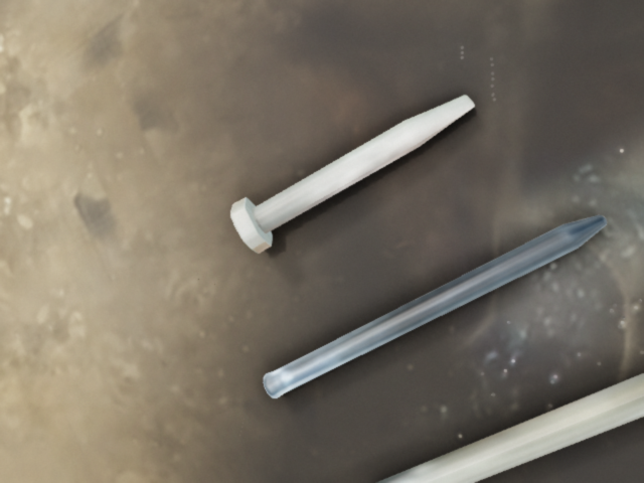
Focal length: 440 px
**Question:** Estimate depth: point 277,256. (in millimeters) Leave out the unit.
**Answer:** 288

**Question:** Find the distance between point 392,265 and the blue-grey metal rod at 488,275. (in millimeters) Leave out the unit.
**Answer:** 56

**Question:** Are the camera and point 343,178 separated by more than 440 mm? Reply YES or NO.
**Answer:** NO

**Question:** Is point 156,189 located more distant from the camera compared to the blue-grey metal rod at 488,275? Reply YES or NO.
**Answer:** YES

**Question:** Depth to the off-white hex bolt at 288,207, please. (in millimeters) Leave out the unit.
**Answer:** 264

